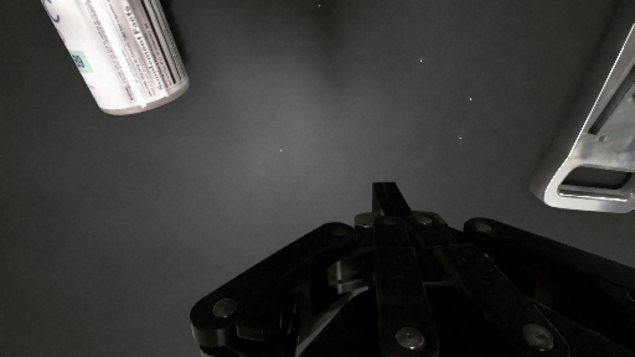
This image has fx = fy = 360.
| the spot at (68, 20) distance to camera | 6in |
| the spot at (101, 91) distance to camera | 7in |
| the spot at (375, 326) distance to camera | 3in |
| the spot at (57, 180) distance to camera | 10in |
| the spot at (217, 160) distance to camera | 10in |
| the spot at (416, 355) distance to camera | 3in |
